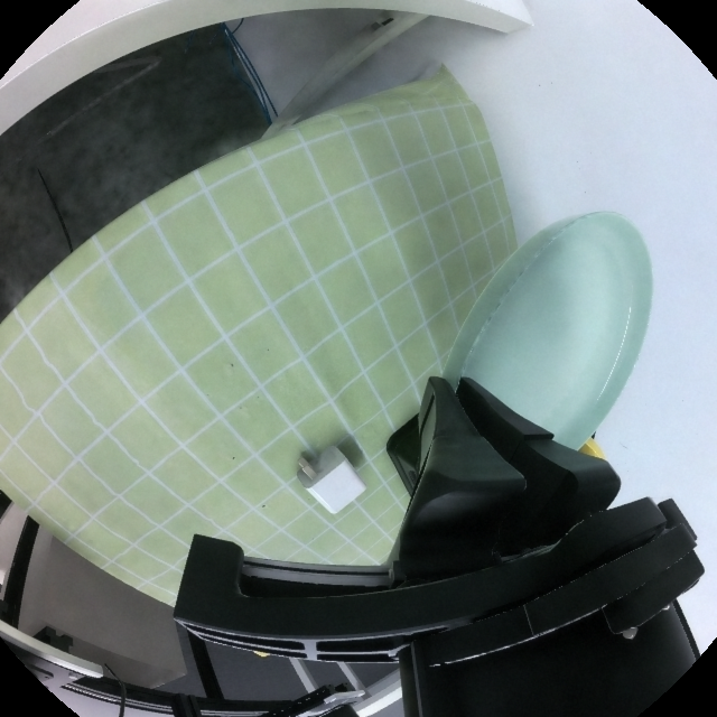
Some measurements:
Of the white block at (335, 469) and point (459, 422), nearest the camera position is point (459, 422).
In camera coordinates, point (328, 334) has a depth of 24.7 centimeters.
Straight-line distance, the white block at (335, 469) to point (9, 360): 27.6 centimeters.
With point (9, 360) set to zero depth, point (211, 484) sits at 11.0 centimeters.
Measured from the camera, the farther of point (329, 35) and point (279, 255) is point (329, 35).
Along the camera's viewing axis, point (89, 517) is 17.1 centimeters out.
